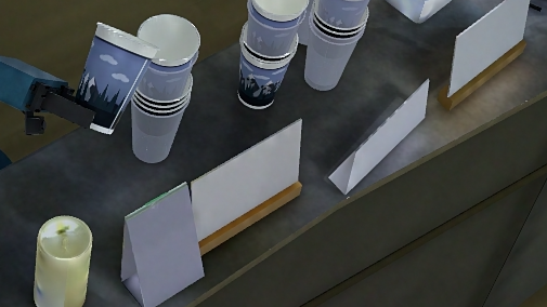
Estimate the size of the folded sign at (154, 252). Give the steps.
True span ≈ 12.5 cm
Edges: (121, 273), (195, 227)
Span in pixels = √((195 - 121)² + (273 - 227)²) = 87 px
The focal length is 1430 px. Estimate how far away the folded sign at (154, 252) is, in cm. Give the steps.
Distance = focal length · true span / span in pixels = 1430 · 12.5 / 87 = 205.5 cm
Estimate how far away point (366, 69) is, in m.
2.425
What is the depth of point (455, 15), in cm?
255.1
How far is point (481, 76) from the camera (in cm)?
242.4
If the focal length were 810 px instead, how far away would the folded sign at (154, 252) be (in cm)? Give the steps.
Distance = focal length · true span / span in pixels = 810 · 12.5 / 87 = 116.4 cm
